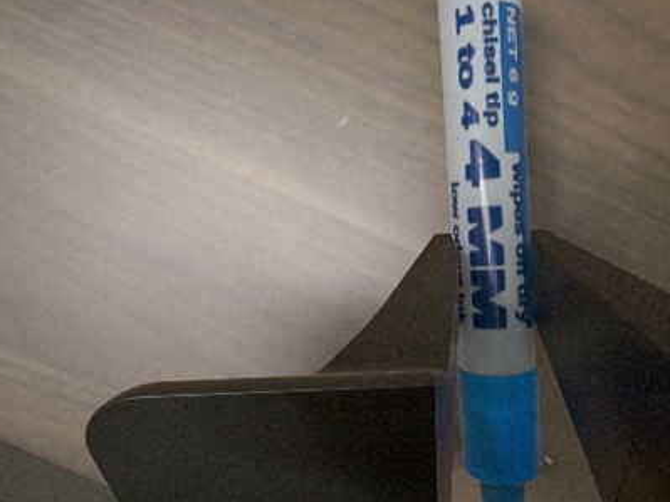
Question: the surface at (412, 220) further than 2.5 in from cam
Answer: Yes.

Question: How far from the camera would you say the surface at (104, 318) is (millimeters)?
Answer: Roughly 164 mm.

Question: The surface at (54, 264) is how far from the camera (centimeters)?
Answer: Roughly 16.6 cm.

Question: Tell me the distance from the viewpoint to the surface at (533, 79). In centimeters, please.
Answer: Roughly 13.8 cm.

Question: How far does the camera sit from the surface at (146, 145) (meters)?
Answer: Roughly 0.159 m.

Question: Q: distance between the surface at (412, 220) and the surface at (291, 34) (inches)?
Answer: Roughly 2.6 in.

